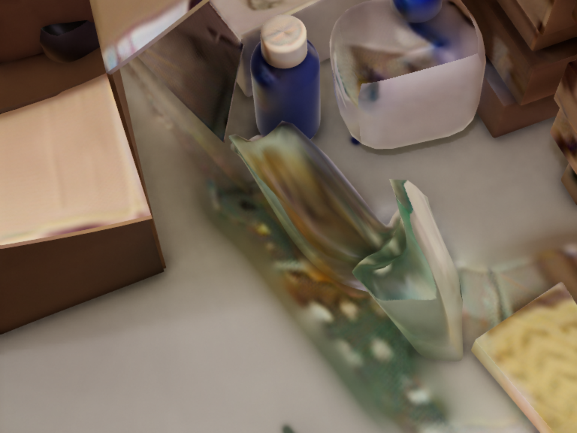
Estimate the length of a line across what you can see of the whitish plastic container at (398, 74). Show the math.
Real size ~ 12.8 cm
Endpoints: (332, 74), (483, 74)
Size in pixels = 483 - 332 = 151 px
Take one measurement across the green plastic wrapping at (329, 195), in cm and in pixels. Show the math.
Real size ~ 22.9 cm
Endpoints: (257, 135), (462, 307)
Size in pixels = sqrt((462 - 257)**2 + (307 - 135)**2) = 268 px
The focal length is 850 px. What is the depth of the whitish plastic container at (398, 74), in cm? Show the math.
Depth = focal length * real size / size in pixels = 850 * 12.8 / 151 = 72.1 cm
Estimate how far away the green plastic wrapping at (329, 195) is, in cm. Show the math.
Depth = focal length * real size / size in pixels = 850 * 22.9 / 268 = 72.6 cm
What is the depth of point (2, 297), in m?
0.662
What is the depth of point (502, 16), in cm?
74.4
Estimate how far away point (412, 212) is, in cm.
70.3
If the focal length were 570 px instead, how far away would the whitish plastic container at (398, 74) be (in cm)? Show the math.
Depth = focal length * real size / size in pixels = 570 * 12.8 / 151 = 48.3 cm
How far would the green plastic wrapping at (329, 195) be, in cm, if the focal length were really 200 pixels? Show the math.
Depth = focal length * real size / size in pixels = 200 * 22.9 / 268 = 17.1 cm
